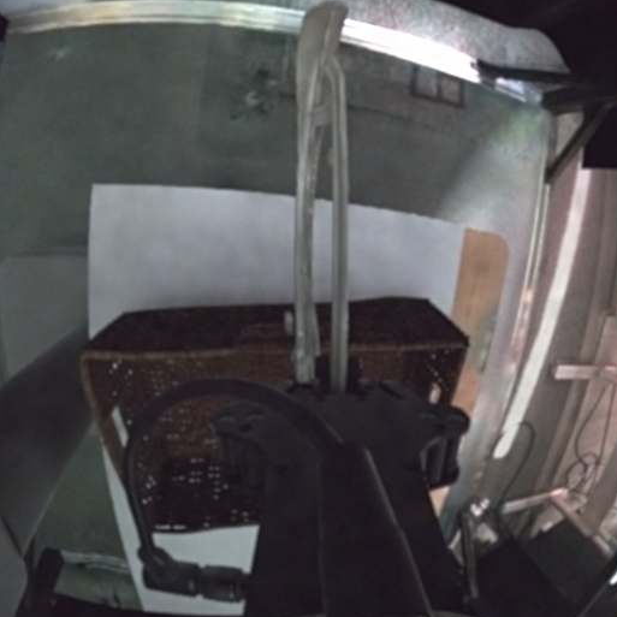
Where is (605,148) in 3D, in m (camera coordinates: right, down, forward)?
(1.092, -0.612, 1.047)

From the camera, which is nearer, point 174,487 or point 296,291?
point 296,291

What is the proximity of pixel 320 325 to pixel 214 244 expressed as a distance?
17.8cm

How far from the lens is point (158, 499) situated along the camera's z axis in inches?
17.00

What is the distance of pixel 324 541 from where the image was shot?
0.098 ft

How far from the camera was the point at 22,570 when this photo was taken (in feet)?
0.92

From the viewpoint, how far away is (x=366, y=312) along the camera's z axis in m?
0.40

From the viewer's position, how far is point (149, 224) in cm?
42.9

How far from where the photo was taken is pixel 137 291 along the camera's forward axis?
445 millimetres

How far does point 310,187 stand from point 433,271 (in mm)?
321

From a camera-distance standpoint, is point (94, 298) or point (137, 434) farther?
point (94, 298)

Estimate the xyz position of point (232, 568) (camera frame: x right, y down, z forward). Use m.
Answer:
(-0.019, 0.061, 0.075)

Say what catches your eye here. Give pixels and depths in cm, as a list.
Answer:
- light grey plastic clothes hanger (318,58): 19.3 cm

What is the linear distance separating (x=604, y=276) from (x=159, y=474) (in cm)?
177.8

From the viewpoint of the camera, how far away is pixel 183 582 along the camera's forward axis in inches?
2.78

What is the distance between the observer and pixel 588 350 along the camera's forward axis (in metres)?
1.42

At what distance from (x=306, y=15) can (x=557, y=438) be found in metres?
1.98

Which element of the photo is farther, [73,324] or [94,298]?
[73,324]
